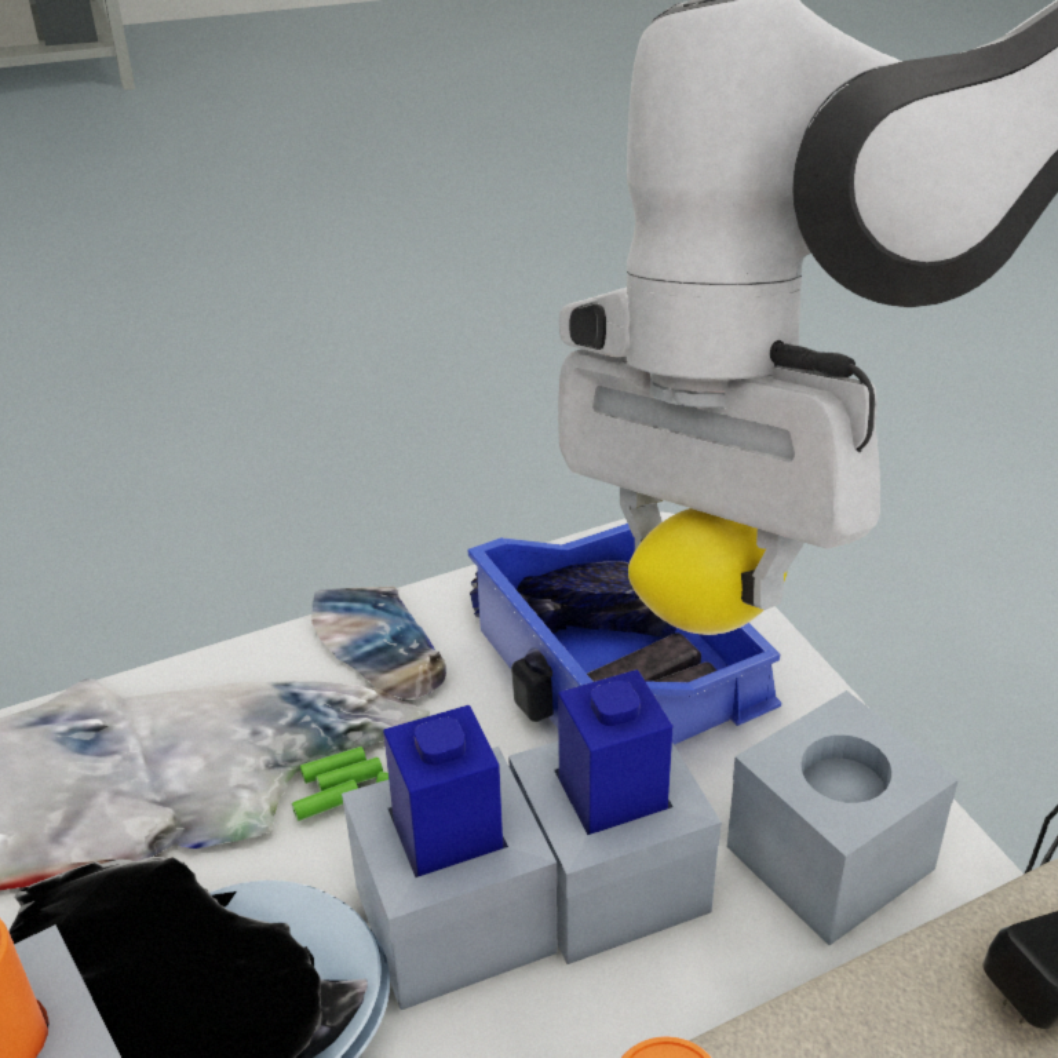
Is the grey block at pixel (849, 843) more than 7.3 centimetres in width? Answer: yes
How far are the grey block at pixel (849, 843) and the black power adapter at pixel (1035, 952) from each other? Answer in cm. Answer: roughly 11 centimetres
